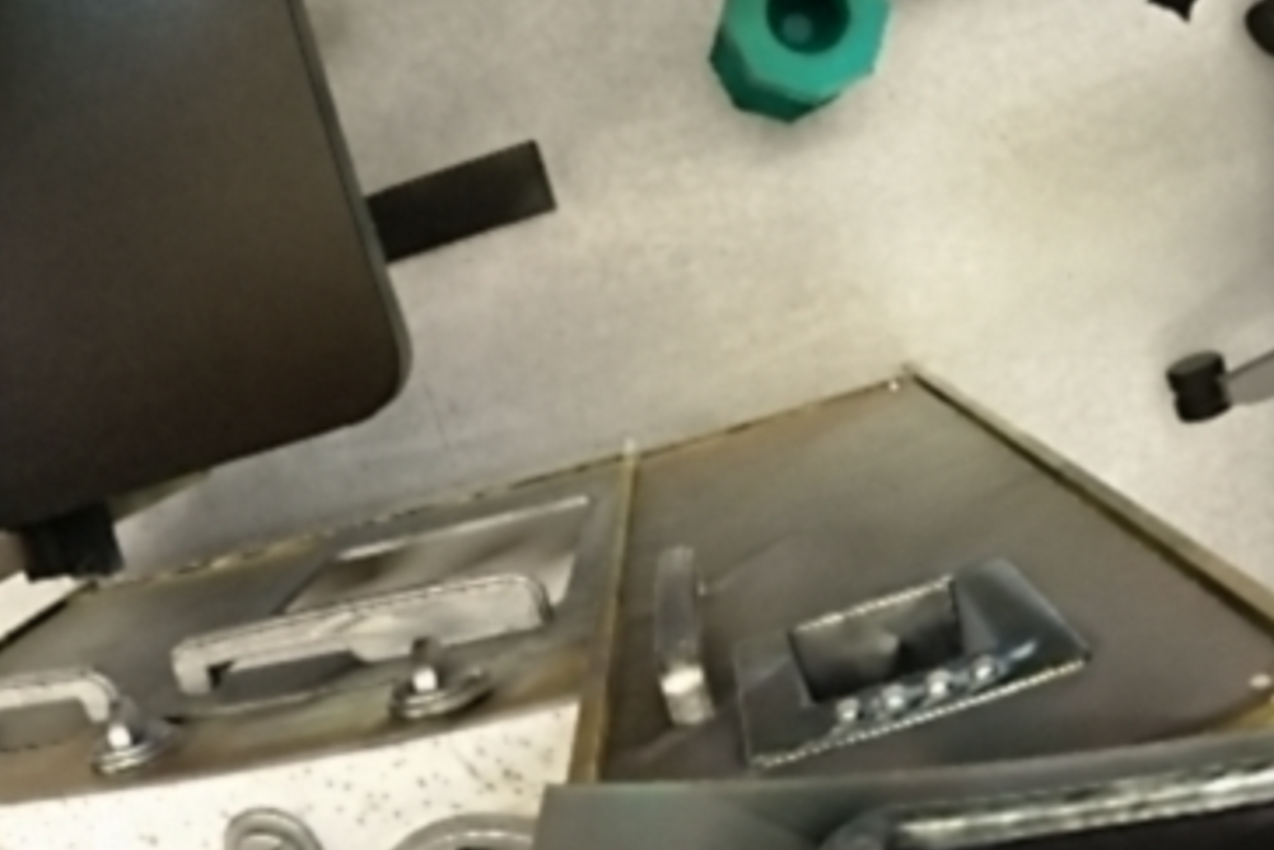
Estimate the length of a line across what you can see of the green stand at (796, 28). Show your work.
True size ≈ 12.3 cm
Endpoints: (721, 6), (878, 53)
Size in the image = √((878 − 721)² + (53 − 6)²) = 164 px
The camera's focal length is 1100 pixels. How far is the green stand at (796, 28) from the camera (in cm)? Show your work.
Distance = focal length × true size / size in the image = 1100 × 12.3 / 164 = 82.5 cm
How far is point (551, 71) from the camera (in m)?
1.01
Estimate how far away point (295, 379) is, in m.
0.32
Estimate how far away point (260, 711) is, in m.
0.57
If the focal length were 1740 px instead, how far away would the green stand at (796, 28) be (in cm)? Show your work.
Distance = focal length × true size / size in the image = 1740 × 12.3 / 164 = 130.5 cm
